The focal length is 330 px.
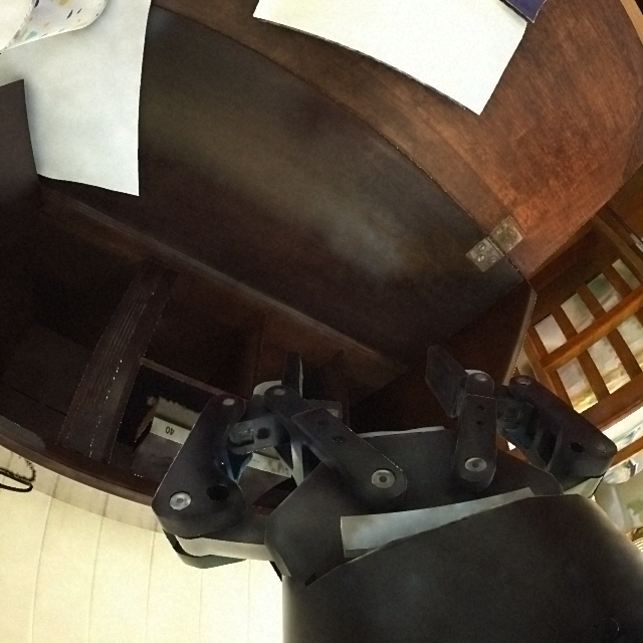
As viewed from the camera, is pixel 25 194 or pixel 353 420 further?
pixel 353 420

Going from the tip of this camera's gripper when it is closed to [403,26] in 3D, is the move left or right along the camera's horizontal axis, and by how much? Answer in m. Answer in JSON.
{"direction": "right", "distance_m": 0.037}

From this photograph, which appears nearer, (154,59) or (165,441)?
(154,59)

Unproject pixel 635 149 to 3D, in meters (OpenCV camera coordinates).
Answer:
(0.385, -0.211, 0.224)

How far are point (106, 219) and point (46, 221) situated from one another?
0.090 m

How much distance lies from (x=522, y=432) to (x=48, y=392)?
0.555 metres

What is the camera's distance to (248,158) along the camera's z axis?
0.264 metres

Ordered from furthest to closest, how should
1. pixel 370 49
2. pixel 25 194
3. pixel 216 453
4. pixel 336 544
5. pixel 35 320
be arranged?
1. pixel 35 320
2. pixel 25 194
3. pixel 370 49
4. pixel 216 453
5. pixel 336 544

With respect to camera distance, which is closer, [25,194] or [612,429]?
[25,194]

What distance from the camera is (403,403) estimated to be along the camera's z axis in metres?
0.471

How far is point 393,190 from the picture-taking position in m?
0.290

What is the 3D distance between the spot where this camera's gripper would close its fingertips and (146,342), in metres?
0.210

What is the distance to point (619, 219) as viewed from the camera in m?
0.564

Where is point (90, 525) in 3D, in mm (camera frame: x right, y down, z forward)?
(-333, 295, 321)

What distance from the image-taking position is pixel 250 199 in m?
0.295

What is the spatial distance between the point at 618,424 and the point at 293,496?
1.390m

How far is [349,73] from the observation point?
0.212 metres

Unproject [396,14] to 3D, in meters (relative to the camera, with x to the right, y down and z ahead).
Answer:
(0.054, -0.220, 0.155)

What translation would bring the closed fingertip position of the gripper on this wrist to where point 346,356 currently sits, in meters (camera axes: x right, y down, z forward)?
(0.013, 0.029, 0.289)

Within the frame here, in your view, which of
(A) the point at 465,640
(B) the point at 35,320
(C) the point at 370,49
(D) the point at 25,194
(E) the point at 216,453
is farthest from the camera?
(B) the point at 35,320

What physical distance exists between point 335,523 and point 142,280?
317mm

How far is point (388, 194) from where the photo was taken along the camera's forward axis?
293 mm

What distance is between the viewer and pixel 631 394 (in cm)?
48.8

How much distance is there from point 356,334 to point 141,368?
0.274 m

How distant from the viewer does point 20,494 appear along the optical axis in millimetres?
272

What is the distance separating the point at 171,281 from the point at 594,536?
1.230ft

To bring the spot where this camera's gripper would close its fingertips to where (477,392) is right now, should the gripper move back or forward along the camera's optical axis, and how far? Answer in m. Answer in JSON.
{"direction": "back", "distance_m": 0.061}
